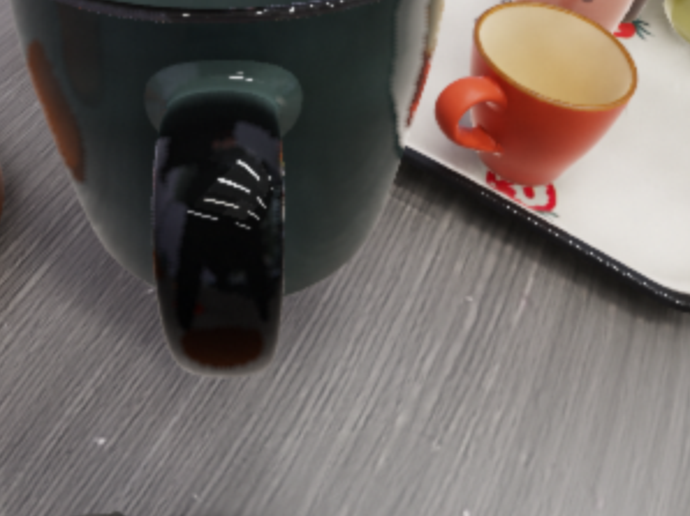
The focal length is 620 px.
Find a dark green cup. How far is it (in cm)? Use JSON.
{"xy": [237, 126], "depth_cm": 7.4}
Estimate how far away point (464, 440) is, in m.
0.172
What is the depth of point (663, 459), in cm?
16.0
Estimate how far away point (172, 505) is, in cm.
16.1
